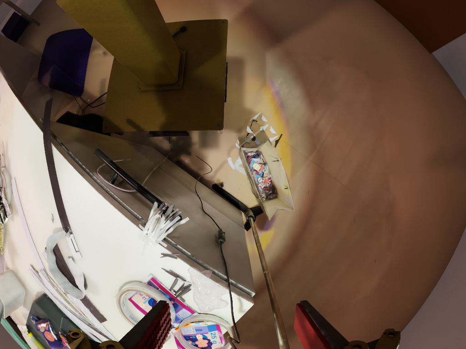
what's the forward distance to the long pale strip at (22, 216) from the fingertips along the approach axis 12.8cm
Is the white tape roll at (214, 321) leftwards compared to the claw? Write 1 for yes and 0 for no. 1
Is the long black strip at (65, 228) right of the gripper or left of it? left
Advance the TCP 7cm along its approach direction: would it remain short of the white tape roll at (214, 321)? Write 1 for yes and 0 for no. 1
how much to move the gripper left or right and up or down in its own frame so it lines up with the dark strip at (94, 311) left by 24.3cm and down by 12.6cm
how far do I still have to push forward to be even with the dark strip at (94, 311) 14.9cm
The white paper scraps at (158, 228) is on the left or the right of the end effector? left
